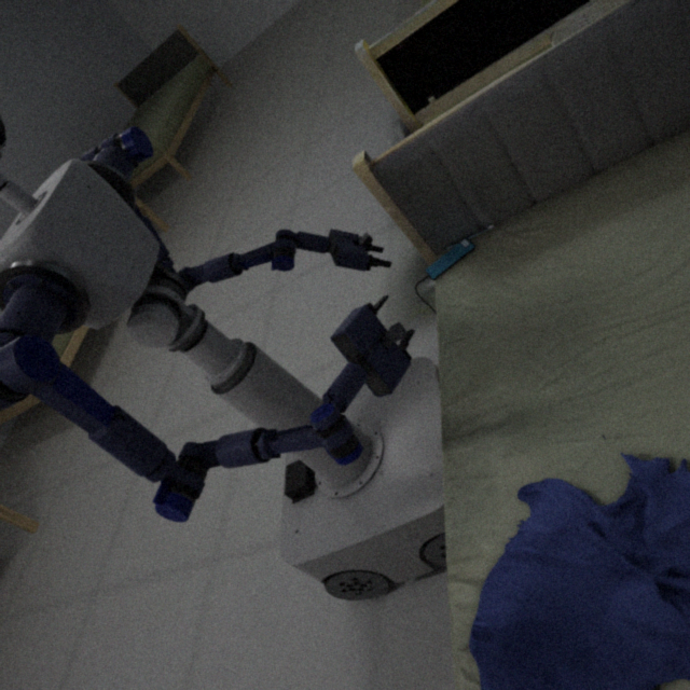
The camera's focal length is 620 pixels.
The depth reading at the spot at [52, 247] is 1.1 metres.
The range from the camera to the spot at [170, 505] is 1.1 metres.
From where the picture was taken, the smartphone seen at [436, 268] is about 1.8 metres away.
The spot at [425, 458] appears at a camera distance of 1.7 metres.
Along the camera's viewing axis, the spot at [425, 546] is 1.7 metres out.
